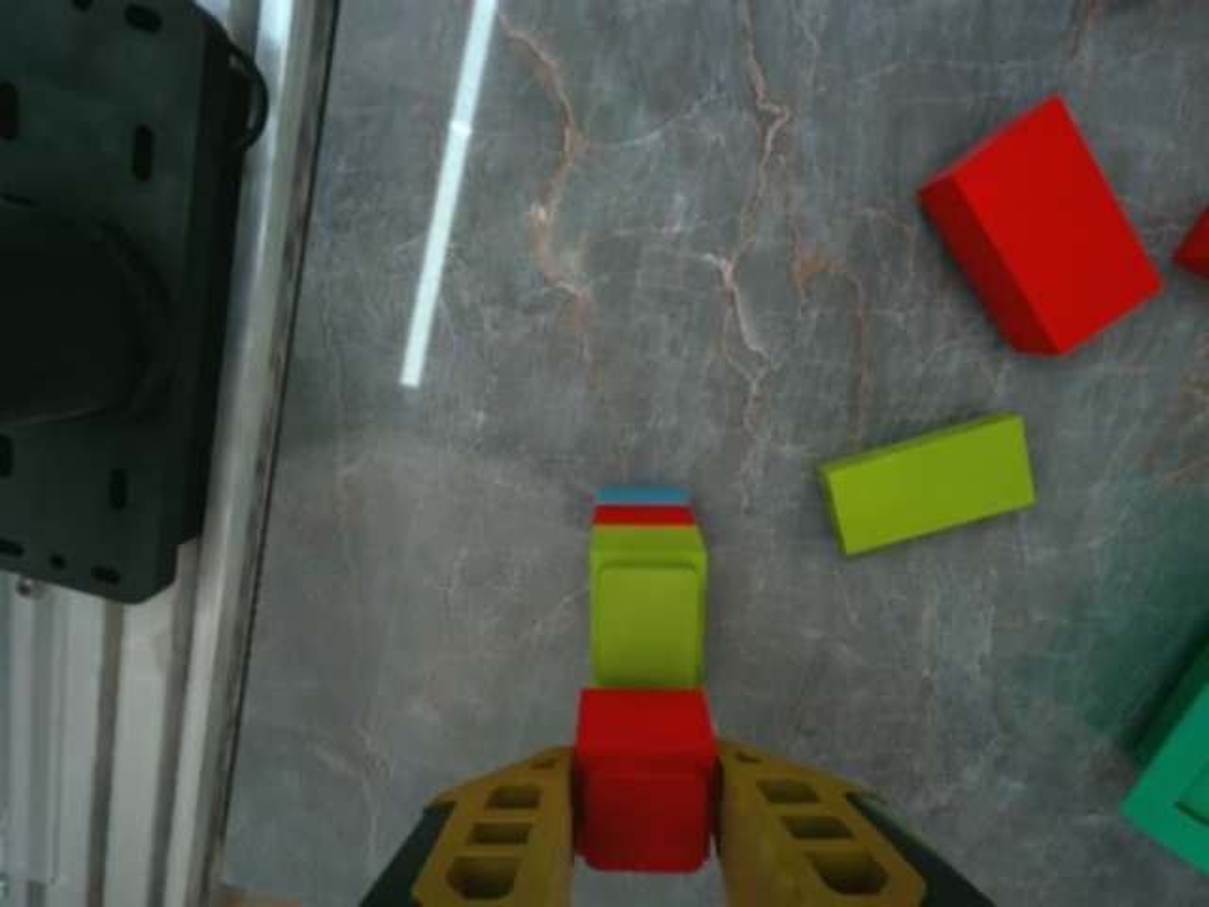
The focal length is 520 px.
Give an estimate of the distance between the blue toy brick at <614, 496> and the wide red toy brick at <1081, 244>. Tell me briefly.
Best guess: 6.1in.
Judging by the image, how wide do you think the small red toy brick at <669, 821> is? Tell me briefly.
Somewhere near 1.2in.
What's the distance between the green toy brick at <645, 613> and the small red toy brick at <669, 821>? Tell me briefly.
Roughly 1.8in in a straight line.
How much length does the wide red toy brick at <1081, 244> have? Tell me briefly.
Best guess, 2.6in.
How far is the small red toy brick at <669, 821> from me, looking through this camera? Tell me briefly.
Estimated at 4.4in.
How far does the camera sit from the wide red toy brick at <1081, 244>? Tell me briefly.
About 5.8in.
